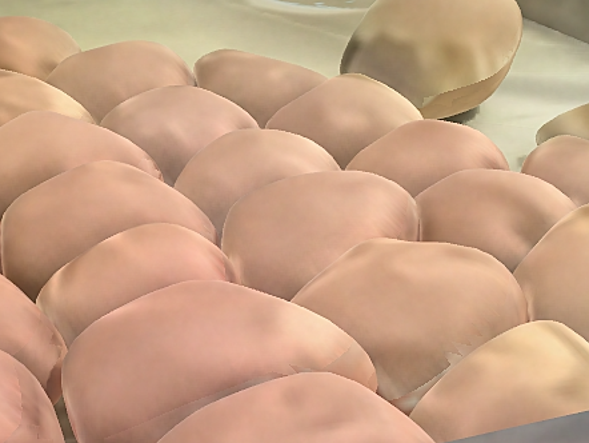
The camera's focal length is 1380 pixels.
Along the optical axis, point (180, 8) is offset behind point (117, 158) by 172 millimeters.
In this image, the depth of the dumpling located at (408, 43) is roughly 289 millimeters.
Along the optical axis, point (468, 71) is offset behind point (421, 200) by 80 millimeters.
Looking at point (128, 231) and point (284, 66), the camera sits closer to point (128, 231).
